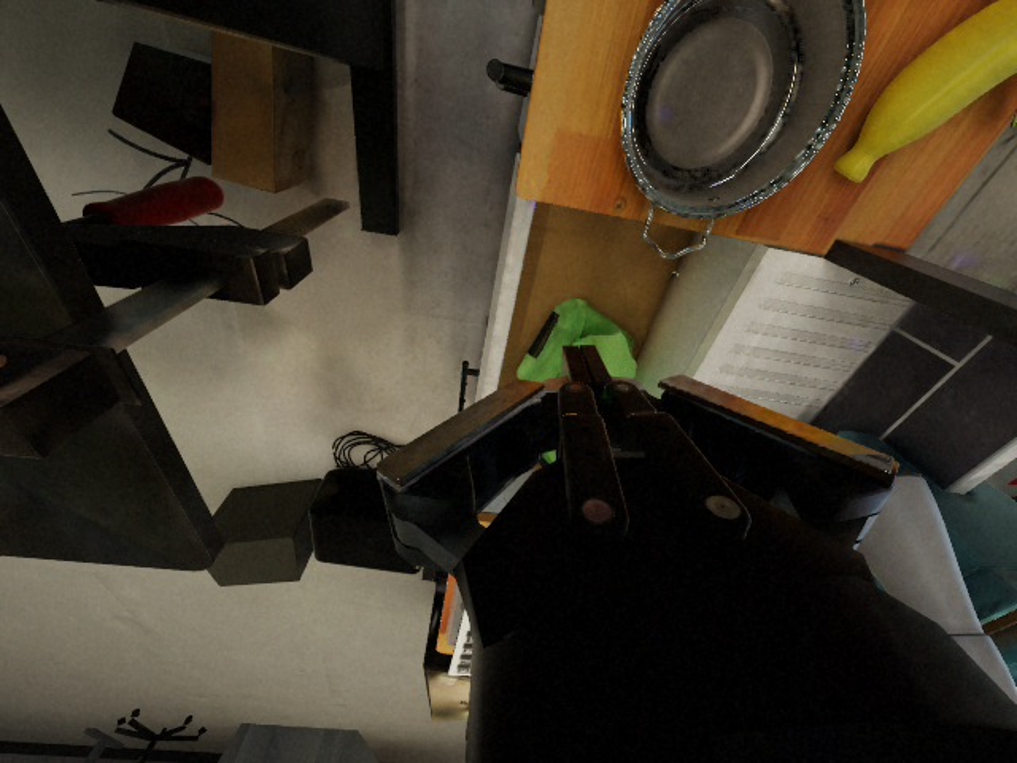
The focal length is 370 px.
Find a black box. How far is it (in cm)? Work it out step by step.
Position in the image: (180, 94)
Edge pixels: (160, 139), (189, 50)
Apparent size = sqrt((189 - 160)^2 + (139 - 50)^2) = 94 px
Physical size: about 14.3 cm
Depth = focal length * physical size / apparent size = 370 * 14.3 / 94 = 56.3 cm
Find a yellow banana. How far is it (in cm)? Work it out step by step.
Position in the image: (992, 29)
Edge pixels: (910, 63), (950, 118)
Apparent size = sqrt((950 - 910)^2 + (118 - 63)^2) = 68 px
Physical size: about 3.1 cm
Depth = focal length * physical size / apparent size = 370 * 3.1 / 68 = 16.9 cm
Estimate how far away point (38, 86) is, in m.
0.641
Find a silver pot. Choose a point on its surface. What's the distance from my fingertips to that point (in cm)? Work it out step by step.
Where the fingertips would meet: at (577, 363), depth: about 17.4 cm
Silver pot: at (726, 126), depth: about 19.4 cm
Forward = object depth - fingertip depth = 19.4 - 17.4 = 2.0 cm
Right of the fingertips: about 8.2 cm
Down from the fingertips: about -12.5 cm
Distance = sqrt(forward^2 + right^2 + down^2) = sqrt(2.0^2 + 8.2^2 + (-12.5)^2) = 15.1 cm
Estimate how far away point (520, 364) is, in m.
0.372
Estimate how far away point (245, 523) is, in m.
1.137
